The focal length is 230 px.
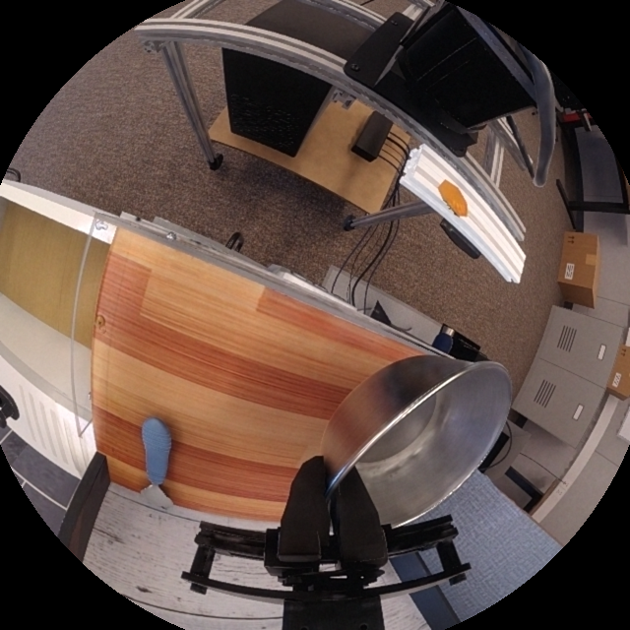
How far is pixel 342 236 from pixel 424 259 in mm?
326

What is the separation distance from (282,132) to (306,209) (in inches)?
11.68

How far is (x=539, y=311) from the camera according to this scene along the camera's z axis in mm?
1127

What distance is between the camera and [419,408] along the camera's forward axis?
0.129 meters

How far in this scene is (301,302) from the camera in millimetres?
139

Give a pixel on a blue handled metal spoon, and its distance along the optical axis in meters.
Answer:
(154, 448), 0.124 meters

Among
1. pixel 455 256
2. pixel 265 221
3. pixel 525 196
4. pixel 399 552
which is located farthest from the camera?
pixel 525 196

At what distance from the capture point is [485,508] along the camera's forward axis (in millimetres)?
170

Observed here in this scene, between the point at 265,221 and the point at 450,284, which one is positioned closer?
the point at 265,221

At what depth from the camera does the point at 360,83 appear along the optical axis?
0.115 m

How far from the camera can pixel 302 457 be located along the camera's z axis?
0.170 meters

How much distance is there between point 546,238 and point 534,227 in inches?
10.77

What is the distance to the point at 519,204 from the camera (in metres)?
0.855

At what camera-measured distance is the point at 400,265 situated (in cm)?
73.7

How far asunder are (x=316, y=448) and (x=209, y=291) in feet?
0.475

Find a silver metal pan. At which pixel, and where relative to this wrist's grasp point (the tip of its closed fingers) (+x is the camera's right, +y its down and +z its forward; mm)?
(416,427), offset (63, 2, 39)

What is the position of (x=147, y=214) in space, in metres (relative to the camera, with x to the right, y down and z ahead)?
(-0.475, -0.286, 0.503)

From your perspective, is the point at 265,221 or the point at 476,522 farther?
the point at 265,221

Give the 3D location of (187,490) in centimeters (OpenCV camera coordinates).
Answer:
(-11.9, 16.4, 15.2)
